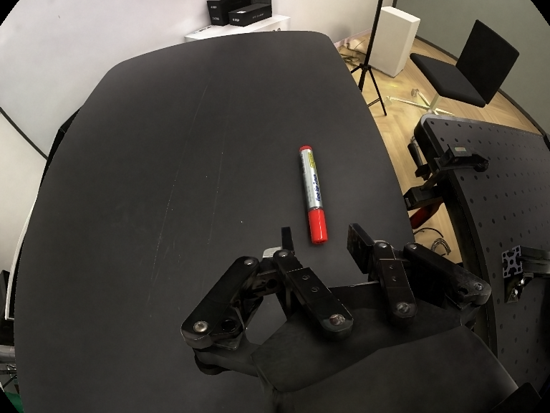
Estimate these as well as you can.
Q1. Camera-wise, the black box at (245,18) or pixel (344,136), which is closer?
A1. Pixel (344,136)

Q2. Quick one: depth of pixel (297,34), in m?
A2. 0.501 metres

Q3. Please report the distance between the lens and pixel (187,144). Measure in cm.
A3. 32.1 centimetres

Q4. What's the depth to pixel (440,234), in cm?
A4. 100.6 centimetres

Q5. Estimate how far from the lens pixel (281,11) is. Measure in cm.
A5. 111.8 centimetres

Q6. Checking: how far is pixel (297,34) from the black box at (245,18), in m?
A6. 0.508 metres

